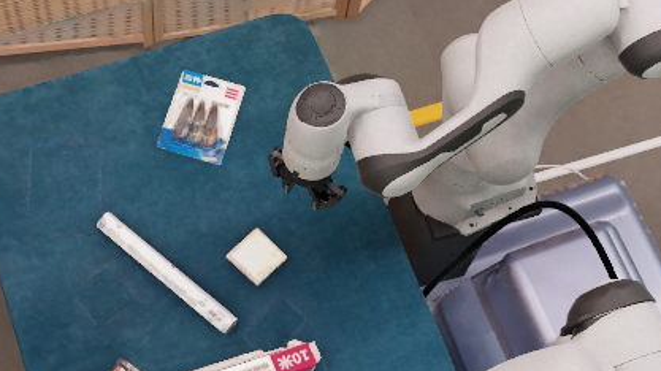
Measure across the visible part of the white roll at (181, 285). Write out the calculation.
Actual span ≈ 31.1 cm
Opposite edges: (101, 218), (232, 327)
Span in the image = √((232 − 101)² + (327 − 218)²) = 170 px
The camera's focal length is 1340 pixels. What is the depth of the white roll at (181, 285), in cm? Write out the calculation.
Distance from the camera = focal length × actual span ÷ span in the image = 1340 × 31.1 ÷ 170 = 245.1 cm
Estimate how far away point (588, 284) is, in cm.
236.7
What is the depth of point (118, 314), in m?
2.400
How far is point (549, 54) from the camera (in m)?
1.820
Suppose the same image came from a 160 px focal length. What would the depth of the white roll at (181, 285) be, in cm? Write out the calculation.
Distance from the camera = focal length × actual span ÷ span in the image = 160 × 31.1 ÷ 170 = 29.3 cm
